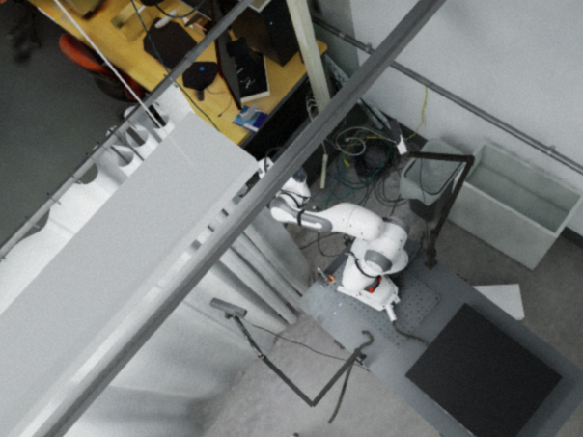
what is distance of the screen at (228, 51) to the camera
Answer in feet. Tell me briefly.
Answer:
Looks like 10.5 feet.
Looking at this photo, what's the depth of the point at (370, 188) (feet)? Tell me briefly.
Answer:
About 13.2 feet from the camera.
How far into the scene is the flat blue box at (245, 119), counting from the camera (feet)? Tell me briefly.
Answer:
The depth is 11.4 feet.
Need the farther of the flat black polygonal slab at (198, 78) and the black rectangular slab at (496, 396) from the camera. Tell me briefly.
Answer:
It would be the flat black polygonal slab.
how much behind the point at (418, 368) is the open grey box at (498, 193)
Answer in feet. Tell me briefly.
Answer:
3.1 feet more distance.
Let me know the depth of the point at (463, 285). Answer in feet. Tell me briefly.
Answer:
Its depth is about 8.6 feet.
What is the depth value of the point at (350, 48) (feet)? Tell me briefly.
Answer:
Somewhere near 12.5 feet.
